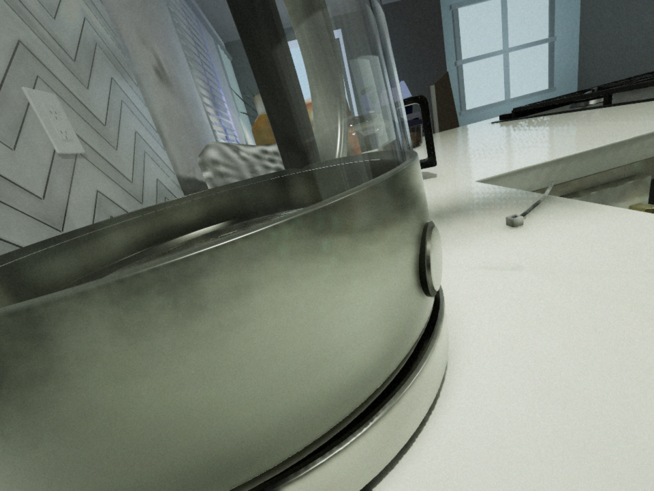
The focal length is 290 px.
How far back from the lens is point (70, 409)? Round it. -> 4 centimetres.
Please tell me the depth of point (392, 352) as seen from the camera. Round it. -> 6 centimetres.
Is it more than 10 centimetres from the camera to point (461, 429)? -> No.
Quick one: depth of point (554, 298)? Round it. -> 11 centimetres.
